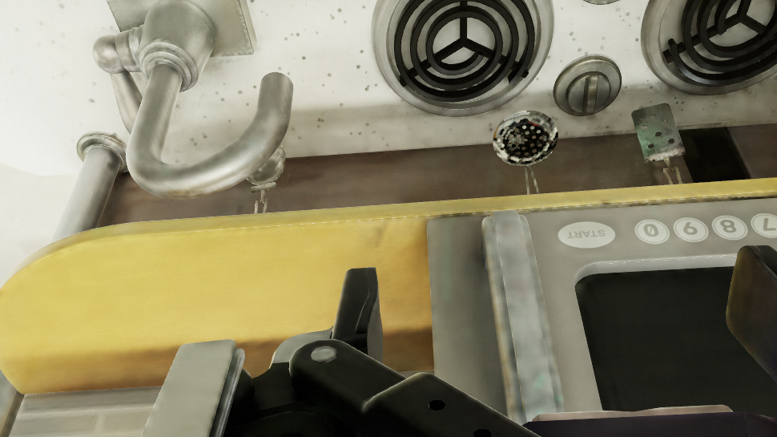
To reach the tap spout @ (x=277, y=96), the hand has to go left.
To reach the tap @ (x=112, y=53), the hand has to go left.
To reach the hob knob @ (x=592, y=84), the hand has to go right.
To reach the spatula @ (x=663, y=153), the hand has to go right.
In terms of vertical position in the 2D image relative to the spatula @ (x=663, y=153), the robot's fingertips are further down.
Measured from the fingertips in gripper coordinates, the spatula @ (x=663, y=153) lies 14.3 cm to the right, 5.0 cm down and 30.1 cm forward.
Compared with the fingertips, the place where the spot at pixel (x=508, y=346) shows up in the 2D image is lower.
